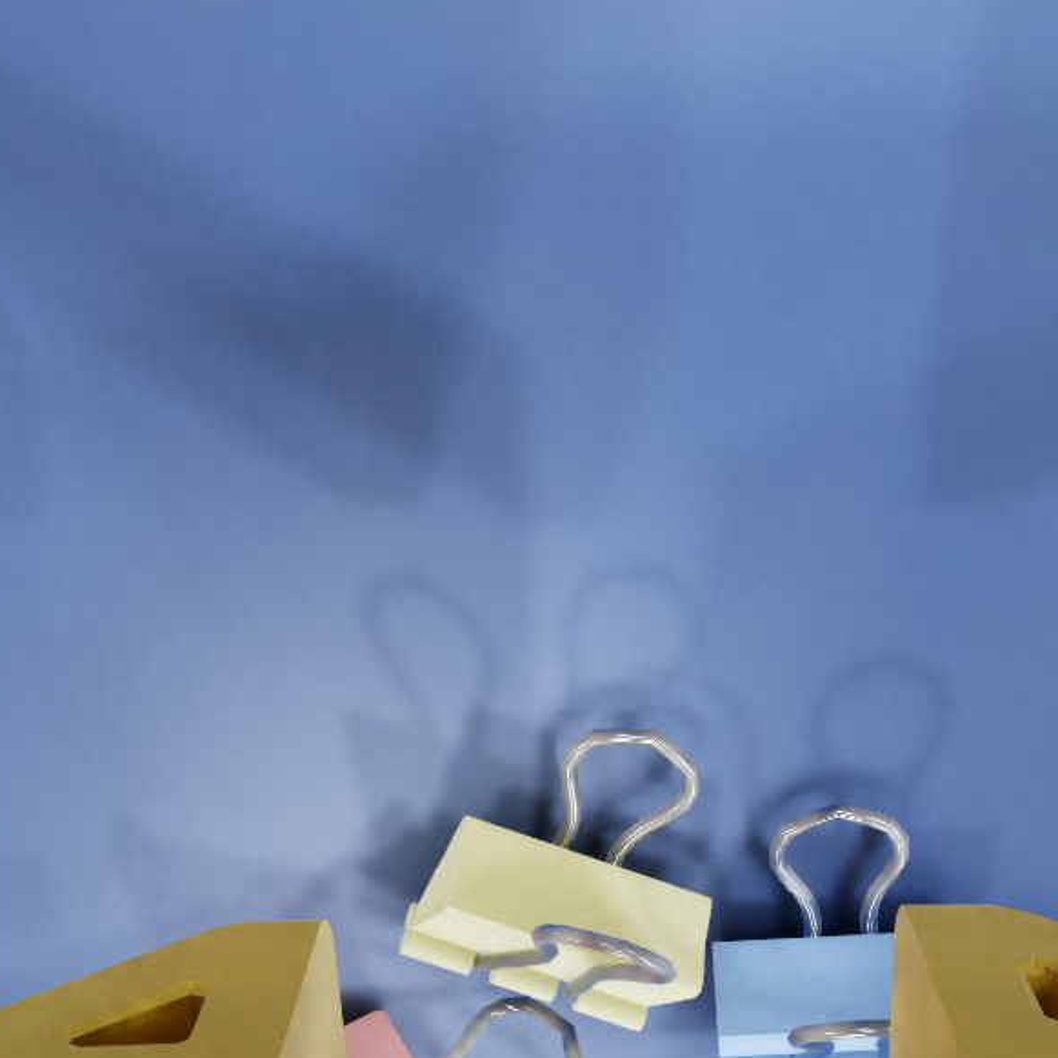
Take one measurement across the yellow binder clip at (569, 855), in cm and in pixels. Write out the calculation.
Physical size ≈ 1.5 cm
Edge pixels: (461, 820), (710, 901)
Apparent size = √((710 - 461)² + (901 - 820)²) = 262 px
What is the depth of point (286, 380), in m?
0.103
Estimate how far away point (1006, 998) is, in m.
0.079
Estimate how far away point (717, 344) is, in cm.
10.1
